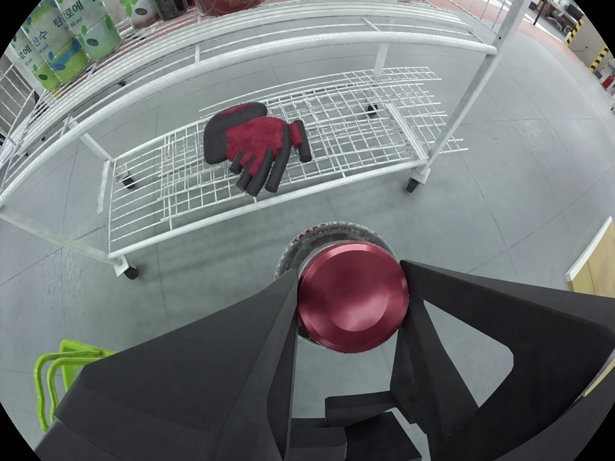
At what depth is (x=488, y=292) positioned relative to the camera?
38mm

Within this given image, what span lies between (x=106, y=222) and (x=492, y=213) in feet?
3.425

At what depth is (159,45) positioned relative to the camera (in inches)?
6.14

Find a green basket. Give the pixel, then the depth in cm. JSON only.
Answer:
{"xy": [90, 353], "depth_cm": 22.1}

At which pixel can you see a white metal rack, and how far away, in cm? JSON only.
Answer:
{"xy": [303, 8], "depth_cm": 16.8}

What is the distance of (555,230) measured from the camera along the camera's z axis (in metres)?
0.492

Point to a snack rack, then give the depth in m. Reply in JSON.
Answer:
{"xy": [390, 37], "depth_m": 0.160}

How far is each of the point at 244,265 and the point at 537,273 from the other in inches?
30.48

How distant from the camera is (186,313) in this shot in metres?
0.443

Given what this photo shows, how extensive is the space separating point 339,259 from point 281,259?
4.4 centimetres

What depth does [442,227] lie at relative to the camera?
0.499m

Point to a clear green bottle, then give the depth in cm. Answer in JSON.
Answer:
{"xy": [104, 46], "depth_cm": 16.6}

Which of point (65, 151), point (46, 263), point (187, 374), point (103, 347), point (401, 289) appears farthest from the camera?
point (65, 151)

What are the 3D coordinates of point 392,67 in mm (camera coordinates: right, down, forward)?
(301, -579, 690)

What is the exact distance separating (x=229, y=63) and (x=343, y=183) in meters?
0.293

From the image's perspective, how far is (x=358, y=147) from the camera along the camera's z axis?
0.567 meters

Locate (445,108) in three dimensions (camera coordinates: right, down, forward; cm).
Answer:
(44.6, -39.3, 62.7)

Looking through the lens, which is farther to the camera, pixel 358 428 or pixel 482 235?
pixel 482 235

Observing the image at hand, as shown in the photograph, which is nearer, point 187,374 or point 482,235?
point 187,374

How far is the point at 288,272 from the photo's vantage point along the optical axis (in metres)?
0.078

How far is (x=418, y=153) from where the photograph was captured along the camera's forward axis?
1.343ft
